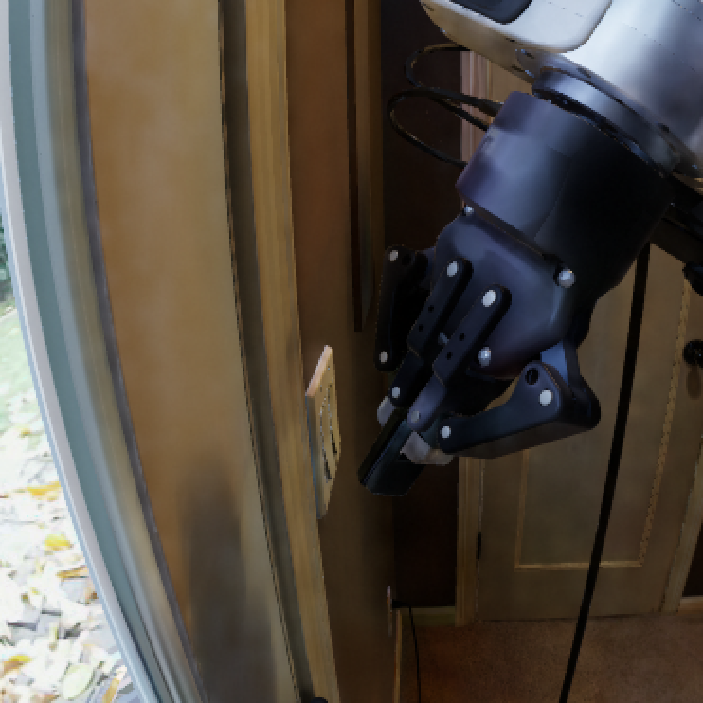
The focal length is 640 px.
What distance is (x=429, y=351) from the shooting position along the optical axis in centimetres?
25.7

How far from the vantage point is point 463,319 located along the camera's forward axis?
0.25m

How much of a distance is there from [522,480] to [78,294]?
5.344 ft

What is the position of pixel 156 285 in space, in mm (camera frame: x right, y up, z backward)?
(-68, 24, -217)

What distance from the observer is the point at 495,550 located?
1.76 m

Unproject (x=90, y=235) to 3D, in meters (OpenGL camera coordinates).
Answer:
(-0.076, 0.035, -0.176)

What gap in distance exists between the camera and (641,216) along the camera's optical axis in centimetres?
20.5

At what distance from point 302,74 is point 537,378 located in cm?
34.5

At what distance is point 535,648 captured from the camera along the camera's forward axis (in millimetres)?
1726

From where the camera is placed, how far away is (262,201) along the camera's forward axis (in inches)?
12.51

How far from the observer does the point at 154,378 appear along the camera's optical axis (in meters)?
0.21

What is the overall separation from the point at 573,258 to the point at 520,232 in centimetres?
2.0

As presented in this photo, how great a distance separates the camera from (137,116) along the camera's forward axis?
19.5cm

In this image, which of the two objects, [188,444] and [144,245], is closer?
[144,245]

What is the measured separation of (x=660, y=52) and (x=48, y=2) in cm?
18.2

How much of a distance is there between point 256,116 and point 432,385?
16.0cm

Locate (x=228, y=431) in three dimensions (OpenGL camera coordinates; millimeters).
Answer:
(-59, -37, -299)

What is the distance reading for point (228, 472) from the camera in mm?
296

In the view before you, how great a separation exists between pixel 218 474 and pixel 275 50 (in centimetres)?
21.6
